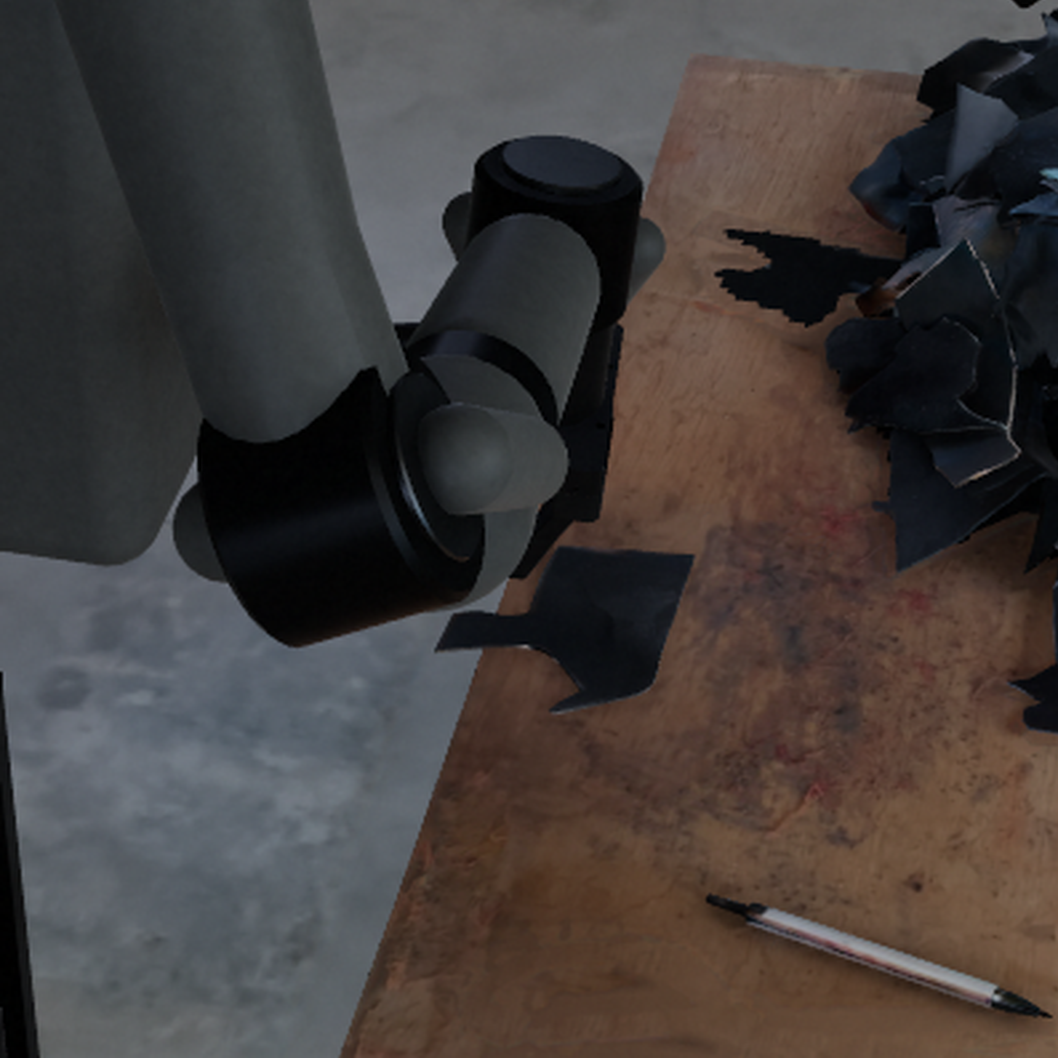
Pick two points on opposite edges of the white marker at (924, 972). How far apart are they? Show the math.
Actual span ≈ 14.9 cm
Edges: (706, 897), (1052, 1017)
Span in pixels = √((1052 - 706)² + (1017 - 897)²) = 366 px
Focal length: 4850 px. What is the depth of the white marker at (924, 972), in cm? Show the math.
Distance = focal length · actual span / span in pixels = 4850 · 14.9 / 366 = 197.4 cm
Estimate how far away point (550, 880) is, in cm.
194.2
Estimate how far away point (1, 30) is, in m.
1.75
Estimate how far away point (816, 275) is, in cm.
227.6
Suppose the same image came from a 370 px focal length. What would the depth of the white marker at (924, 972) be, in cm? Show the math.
Distance = focal length · actual span / span in pixels = 370 · 14.9 / 366 = 15.1 cm
